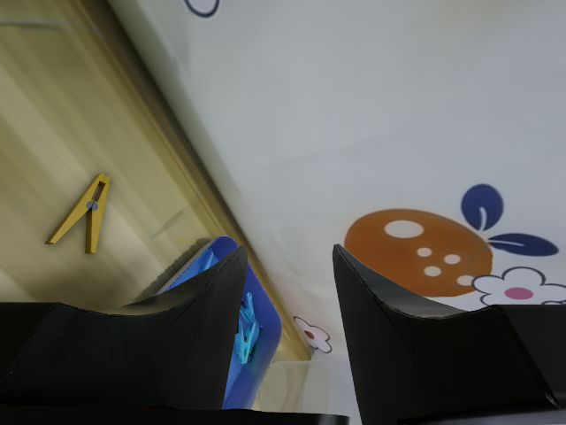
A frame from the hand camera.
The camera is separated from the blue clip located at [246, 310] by 13.7 inches.
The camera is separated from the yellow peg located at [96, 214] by 8.9 inches.
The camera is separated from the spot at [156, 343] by 2.4 inches.
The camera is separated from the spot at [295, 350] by 18.2 inches.
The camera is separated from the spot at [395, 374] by 2.5 inches.
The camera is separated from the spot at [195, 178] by 13.3 inches.
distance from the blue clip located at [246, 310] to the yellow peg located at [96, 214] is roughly 8.4 inches
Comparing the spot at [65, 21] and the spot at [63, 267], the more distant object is the spot at [65, 21].
